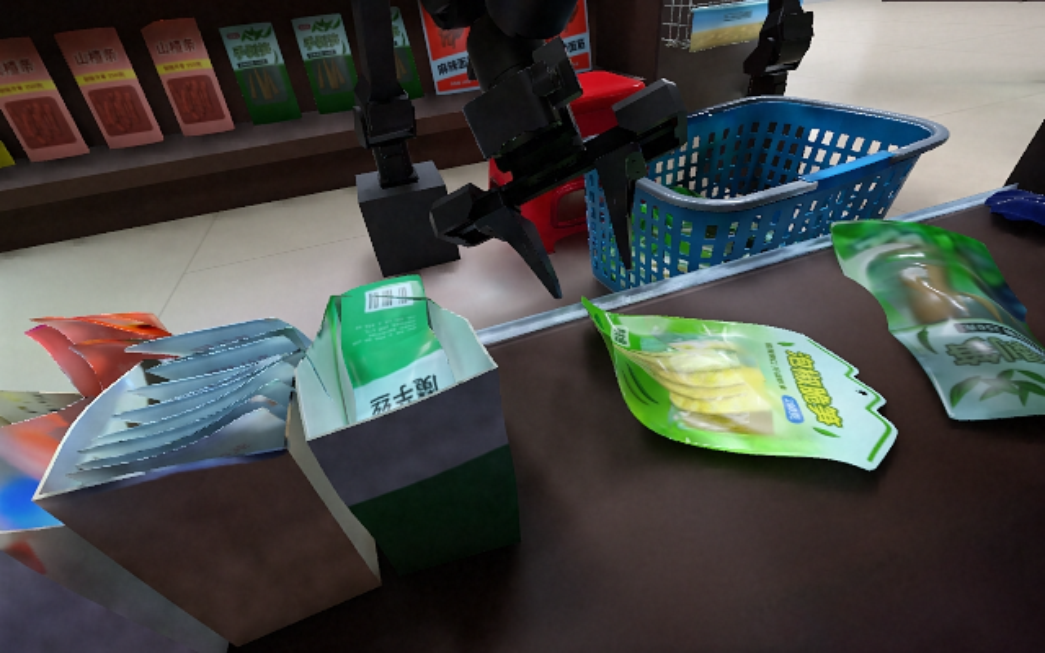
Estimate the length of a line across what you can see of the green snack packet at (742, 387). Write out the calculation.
True size ≈ 17.2 cm
Edge pixels: (614, 368), (878, 409)
Size in the image = √((878 − 614)² + (409 − 368)²) = 267 px
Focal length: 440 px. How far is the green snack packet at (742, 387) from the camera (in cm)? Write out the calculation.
Distance = focal length × true size / size in the image = 440 × 17.2 / 267 = 28.3 cm
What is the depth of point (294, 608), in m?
0.222
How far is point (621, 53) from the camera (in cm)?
130.6
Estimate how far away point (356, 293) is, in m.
0.324
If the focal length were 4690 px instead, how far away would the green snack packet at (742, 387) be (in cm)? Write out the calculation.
Distance = focal length × true size / size in the image = 4690 × 17.2 / 267 = 302.1 cm
